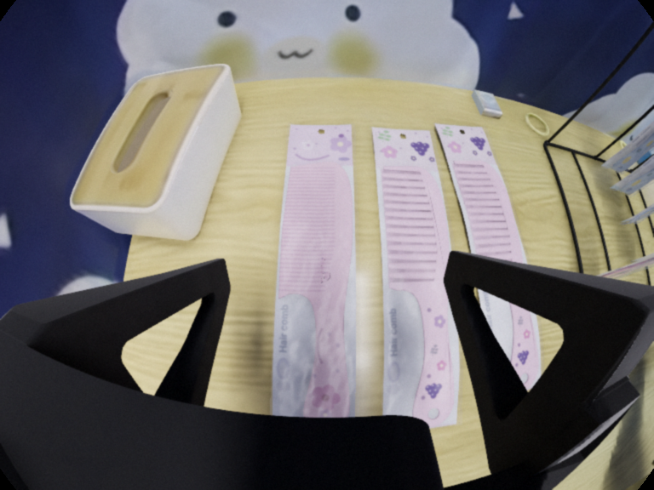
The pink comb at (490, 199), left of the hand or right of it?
Right!

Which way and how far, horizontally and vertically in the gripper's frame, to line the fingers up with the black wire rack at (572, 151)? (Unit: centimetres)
The gripper should go 31.6 cm to the right and 5.5 cm up.

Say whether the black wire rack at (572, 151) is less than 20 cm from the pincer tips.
no

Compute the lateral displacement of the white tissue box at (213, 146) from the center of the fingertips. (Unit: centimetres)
Something like 10.1 cm to the left.

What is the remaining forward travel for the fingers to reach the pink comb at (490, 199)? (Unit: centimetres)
12.2 cm.

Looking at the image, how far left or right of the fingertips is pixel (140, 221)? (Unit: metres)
Looks like 0.142 m to the left.

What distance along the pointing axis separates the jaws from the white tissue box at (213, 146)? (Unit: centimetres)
Roughly 13.7 cm.

